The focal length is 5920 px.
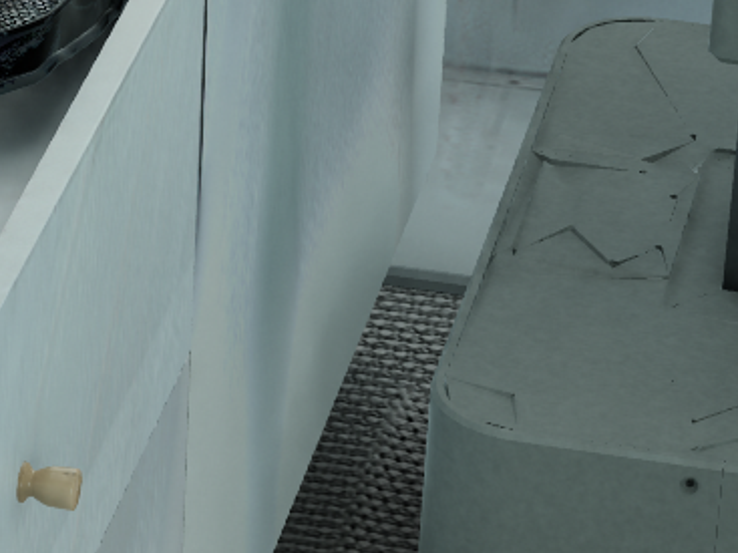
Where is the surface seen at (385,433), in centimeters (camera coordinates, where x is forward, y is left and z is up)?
(339.3, -0.9, -9.0)

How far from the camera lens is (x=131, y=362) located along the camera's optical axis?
2.53 m

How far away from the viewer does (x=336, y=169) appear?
3040 millimetres

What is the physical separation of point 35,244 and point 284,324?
25.33 inches

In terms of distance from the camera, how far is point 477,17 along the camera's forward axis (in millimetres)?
3814

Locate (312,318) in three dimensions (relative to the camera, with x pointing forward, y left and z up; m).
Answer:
(3.024, 0.029, -0.022)

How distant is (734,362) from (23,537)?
0.69 m

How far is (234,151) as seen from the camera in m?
2.72

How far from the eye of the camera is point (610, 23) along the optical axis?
3.31 m

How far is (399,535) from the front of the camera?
329.0 centimetres

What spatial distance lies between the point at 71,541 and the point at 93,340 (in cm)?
8.4

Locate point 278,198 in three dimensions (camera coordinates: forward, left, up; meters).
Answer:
(2.867, 0.044, 0.038)

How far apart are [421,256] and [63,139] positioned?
122.6 cm

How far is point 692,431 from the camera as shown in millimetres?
2896

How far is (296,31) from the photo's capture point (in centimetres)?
285.6

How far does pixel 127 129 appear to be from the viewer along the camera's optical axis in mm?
2457
